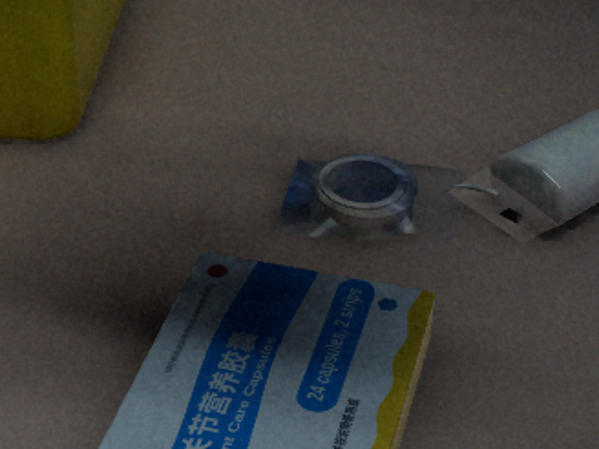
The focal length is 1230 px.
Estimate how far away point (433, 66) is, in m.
0.552
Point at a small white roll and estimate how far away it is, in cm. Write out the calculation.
Position in the image: (556, 172)
Edges: (543, 133), (587, 209)
Apparent size = √((587 - 543)² + (209 - 133)²) = 88 px
Actual size ≈ 3.4 cm
Depth = focal length × actual size / apparent size = 1230 × 3.4 / 88 = 47.5 cm
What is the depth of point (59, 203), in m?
0.486
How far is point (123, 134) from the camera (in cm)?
52.1
